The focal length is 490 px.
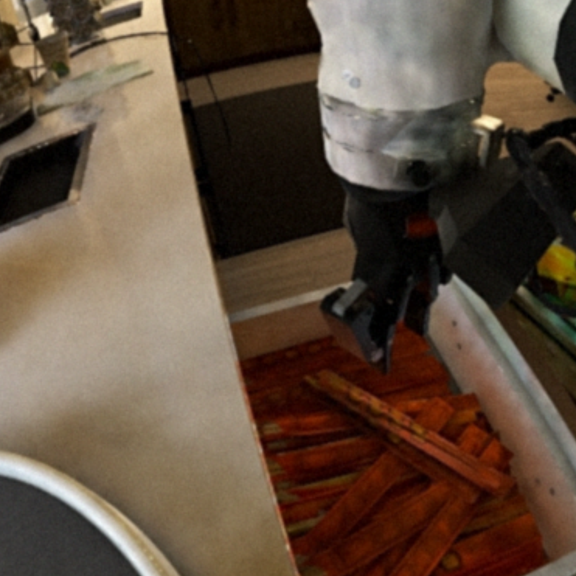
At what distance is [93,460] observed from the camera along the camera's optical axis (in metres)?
0.328

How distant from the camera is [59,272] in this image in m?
0.501

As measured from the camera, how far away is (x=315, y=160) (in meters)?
2.287

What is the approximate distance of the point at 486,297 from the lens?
213 mm

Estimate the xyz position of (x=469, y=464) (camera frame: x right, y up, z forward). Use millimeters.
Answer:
(162, -154, 397)

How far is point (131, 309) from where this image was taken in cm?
43.8

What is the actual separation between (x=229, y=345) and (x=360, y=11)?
271 mm

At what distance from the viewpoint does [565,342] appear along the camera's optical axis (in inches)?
18.69

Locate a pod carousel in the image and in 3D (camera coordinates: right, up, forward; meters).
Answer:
[76, 25], at (-0.712, 0.906, 1.421)

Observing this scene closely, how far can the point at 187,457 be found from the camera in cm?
32.2

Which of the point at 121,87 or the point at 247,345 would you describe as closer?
the point at 247,345

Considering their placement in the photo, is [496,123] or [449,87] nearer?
[449,87]

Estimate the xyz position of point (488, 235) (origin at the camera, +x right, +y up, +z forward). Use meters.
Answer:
(0.090, 0.026, 0.211)

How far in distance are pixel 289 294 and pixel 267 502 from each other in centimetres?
138.4

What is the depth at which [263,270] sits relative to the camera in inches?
69.85

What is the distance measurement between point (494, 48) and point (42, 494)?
0.383 meters

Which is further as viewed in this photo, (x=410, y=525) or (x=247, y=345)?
(x=247, y=345)

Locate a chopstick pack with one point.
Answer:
(413, 514)

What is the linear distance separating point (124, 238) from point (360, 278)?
1.033ft
